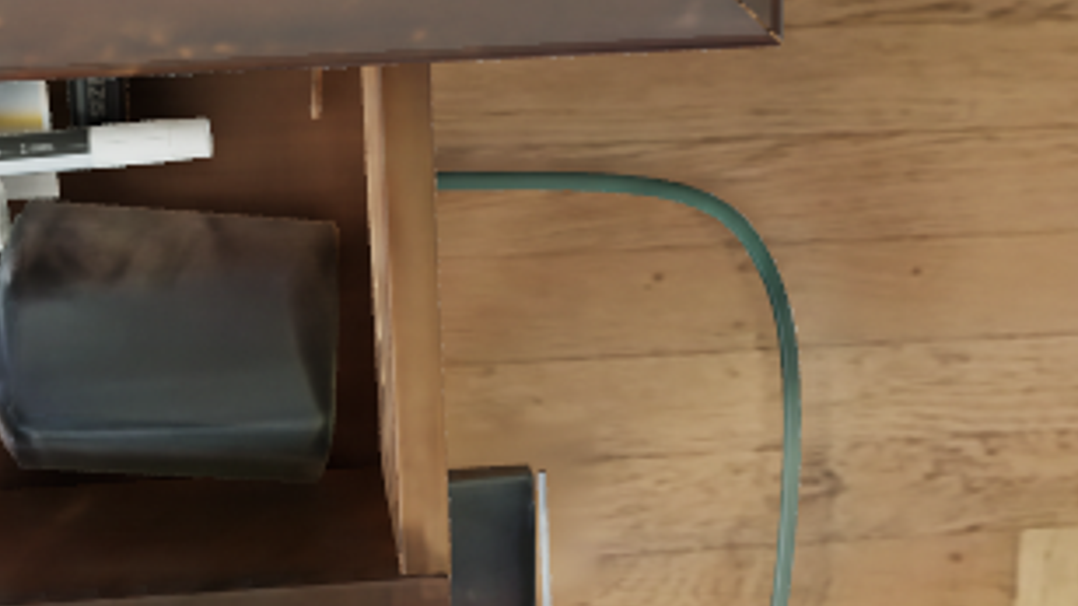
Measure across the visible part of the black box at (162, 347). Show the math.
True span ≈ 6.7 cm
Endpoints: (156, 475), (170, 210)
Span in the image = √((170 − 156)² + (475 − 210)²) = 265 px
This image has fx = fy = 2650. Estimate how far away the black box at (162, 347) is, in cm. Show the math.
Depth = focal length × true span ÷ span in the image = 2650 × 6.7 ÷ 265 = 67.0 cm
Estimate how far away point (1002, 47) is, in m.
1.253
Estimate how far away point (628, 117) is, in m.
1.234
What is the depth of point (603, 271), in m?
1.260
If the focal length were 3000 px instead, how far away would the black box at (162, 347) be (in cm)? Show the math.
Depth = focal length × true span ÷ span in the image = 3000 × 6.7 ÷ 265 = 75.8 cm
